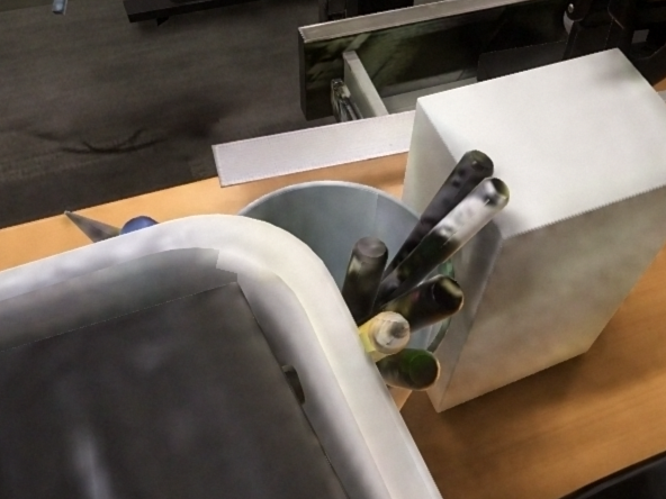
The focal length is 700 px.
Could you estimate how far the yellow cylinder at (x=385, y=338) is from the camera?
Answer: 4.4 inches
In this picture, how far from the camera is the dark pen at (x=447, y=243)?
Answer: 7.0 inches
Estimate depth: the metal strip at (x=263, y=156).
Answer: 12.7 inches
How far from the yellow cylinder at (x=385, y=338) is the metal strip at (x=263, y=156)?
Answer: 8.7 inches
